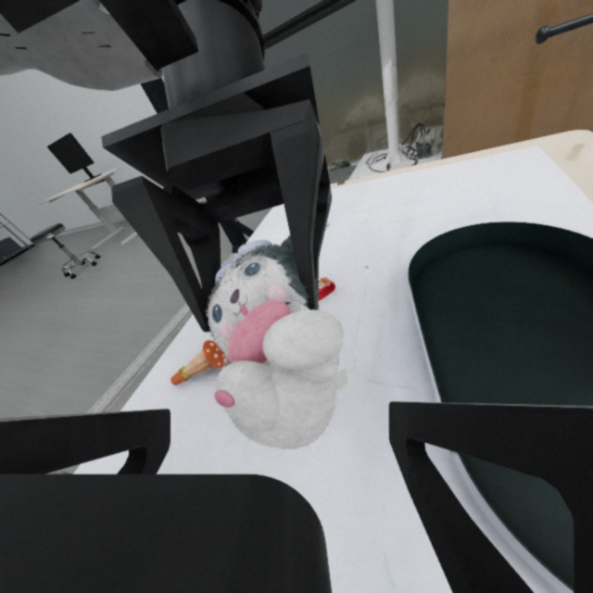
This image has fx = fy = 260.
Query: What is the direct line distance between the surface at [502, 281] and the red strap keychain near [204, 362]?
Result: approx. 0.320 m
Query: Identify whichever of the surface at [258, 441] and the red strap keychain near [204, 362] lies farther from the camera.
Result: the red strap keychain near [204, 362]
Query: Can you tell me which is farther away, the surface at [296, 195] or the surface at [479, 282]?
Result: the surface at [479, 282]
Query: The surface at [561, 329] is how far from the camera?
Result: approx. 0.205 m
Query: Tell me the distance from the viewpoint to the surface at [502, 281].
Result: approx. 0.255 m
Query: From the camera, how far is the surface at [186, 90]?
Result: approx. 0.119 m
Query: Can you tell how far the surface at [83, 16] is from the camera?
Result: approx. 0.153 m
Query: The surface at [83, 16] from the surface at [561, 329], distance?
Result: approx. 0.393 m
